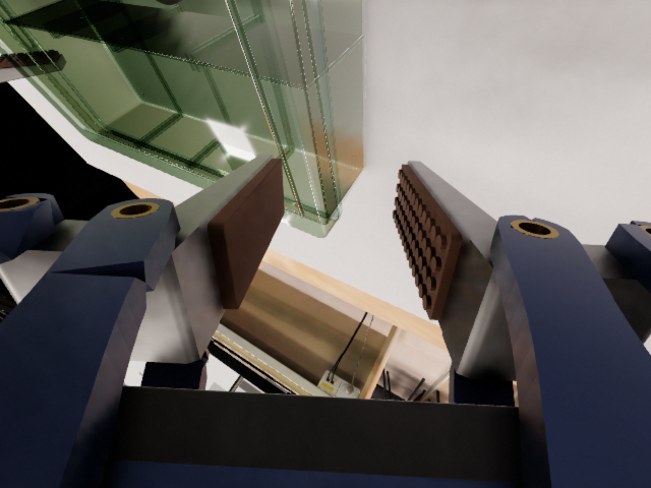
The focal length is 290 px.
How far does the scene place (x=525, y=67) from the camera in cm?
8.7

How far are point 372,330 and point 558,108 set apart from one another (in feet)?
4.698

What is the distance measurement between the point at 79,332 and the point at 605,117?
0.130 m

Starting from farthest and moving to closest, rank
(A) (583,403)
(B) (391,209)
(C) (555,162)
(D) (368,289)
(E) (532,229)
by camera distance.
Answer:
1. (D) (368,289)
2. (B) (391,209)
3. (C) (555,162)
4. (E) (532,229)
5. (A) (583,403)

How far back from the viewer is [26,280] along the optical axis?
45 millimetres

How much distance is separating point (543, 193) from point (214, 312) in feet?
0.417

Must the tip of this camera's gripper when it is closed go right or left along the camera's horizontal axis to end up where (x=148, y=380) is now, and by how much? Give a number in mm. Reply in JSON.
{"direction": "left", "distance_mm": 34}

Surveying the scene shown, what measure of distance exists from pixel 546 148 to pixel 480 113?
0.086 feet

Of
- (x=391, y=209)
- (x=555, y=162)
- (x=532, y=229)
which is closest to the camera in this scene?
(x=532, y=229)

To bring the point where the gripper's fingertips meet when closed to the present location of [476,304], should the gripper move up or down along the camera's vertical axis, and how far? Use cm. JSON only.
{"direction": "down", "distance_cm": 2.9}

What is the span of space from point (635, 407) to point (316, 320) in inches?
60.08

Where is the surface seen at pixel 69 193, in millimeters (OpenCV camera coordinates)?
(-968, -190, 1146)

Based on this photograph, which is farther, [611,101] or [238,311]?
[238,311]

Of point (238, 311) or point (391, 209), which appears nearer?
point (391, 209)

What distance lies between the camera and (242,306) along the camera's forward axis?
5.202ft

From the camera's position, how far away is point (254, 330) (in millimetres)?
1498

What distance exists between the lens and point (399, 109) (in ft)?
0.394

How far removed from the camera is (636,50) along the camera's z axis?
0.072 meters

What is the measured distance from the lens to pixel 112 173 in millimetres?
435

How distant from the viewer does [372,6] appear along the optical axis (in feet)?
0.321

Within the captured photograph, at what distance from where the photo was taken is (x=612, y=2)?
0.069 m

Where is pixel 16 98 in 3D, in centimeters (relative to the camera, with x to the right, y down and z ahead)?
(-95.3, -45.2, 94.1)

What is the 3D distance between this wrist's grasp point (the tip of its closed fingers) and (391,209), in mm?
75

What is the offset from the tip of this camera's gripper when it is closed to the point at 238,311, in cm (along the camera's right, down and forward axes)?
(-46.2, 38.1, 146.8)

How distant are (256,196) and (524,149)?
0.325ft

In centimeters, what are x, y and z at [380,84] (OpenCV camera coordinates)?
(2.3, -6.4, 11.7)

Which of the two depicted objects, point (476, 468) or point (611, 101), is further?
point (611, 101)
